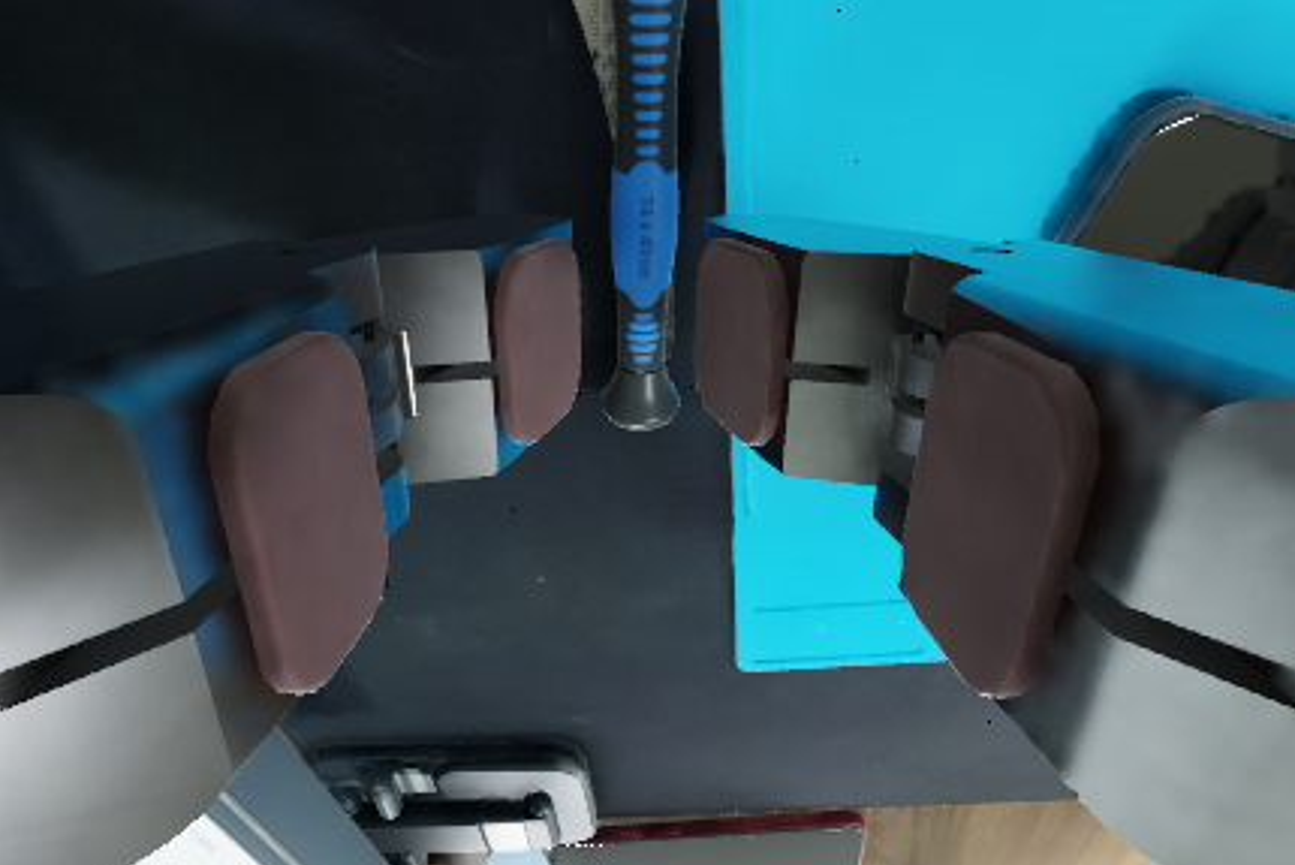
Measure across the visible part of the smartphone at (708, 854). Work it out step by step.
Actual span ~ 16.0 cm
Edge pixels: (548, 864), (863, 845)
Apparent span = sqrt((863 - 548)**2 + (864 - 845)**2) = 316 px
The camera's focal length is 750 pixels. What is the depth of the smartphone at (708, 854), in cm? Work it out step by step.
Distance from the camera = focal length * actual span / apparent span = 750 * 16.0 / 316 = 38.0 cm
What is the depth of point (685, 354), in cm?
19.1
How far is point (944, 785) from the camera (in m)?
0.346
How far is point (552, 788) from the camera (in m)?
0.323
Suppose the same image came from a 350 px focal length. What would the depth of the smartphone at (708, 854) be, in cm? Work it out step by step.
Distance from the camera = focal length * actual span / apparent span = 350 * 16.0 / 316 = 17.7 cm
